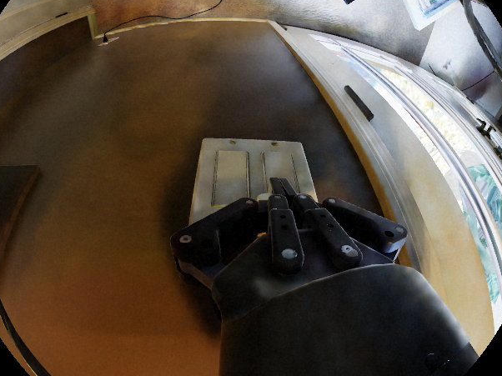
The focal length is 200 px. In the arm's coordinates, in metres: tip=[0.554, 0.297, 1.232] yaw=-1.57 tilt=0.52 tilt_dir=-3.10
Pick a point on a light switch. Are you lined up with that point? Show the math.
Light switch: pixel (232, 182)
Going straight down, the gripper lands at: (245, 17)
Error right in the image ~ -0.038 m
Error up in the image ~ -0.008 m
Image right, in the arm's axes = (cos(yaw), sin(yaw)) = (cos(-1.57), sin(-1.57)) = (0.001, -1.000)
Image up, in the arm's axes = (-sin(yaw), cos(yaw)) = (1.000, 0.001)
Move = error right * image right + error up * image up = -0.038 * (0.001, -1.000) + (-0.008) * (1.000, 0.001) = (-0.008, 0.038) m
Goal = tip + move = (0.554, 0.297) + (-0.008, 0.038) = (0.546, 0.335) m
Distance to move = sqrt((-0.008)**2 + 0.038**2) = 0.039 m
Lined up (within 0.02 m)? 0.039 >= 0.02, so no
